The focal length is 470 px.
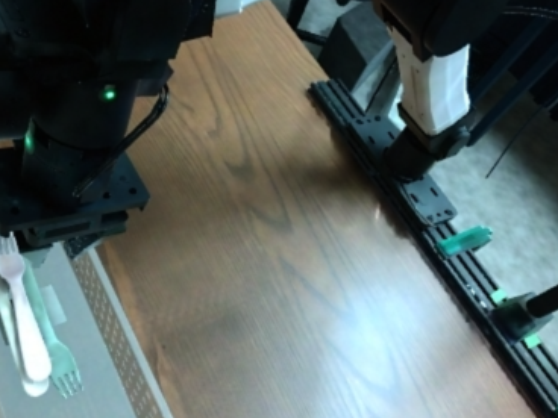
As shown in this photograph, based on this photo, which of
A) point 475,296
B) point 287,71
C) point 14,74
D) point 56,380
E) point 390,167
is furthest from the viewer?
point 287,71

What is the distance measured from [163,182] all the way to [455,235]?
0.404m

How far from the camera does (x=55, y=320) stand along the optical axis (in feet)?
1.466

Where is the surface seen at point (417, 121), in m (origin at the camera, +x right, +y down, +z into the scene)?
(0.162, -0.103, 0.578)

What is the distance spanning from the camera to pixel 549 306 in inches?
22.73

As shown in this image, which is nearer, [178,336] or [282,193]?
[178,336]

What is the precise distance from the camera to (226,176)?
0.633m

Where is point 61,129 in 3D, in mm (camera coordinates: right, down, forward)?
(-120, -44, 250)

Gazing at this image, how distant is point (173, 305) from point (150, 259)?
0.200 ft

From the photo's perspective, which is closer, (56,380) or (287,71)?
(56,380)

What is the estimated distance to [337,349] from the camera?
0.542 metres

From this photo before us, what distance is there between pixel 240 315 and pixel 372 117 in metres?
0.394

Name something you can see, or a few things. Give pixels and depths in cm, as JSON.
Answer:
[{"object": "pale fork", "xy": [0, 296], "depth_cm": 43.2}, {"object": "light green fork", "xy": [58, 353], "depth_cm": 42.7}]

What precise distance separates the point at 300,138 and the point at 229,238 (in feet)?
0.738

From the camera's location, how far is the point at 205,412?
0.452 meters

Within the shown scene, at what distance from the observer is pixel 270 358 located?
1.665ft

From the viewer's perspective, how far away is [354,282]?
604 millimetres

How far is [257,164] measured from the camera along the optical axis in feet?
2.177
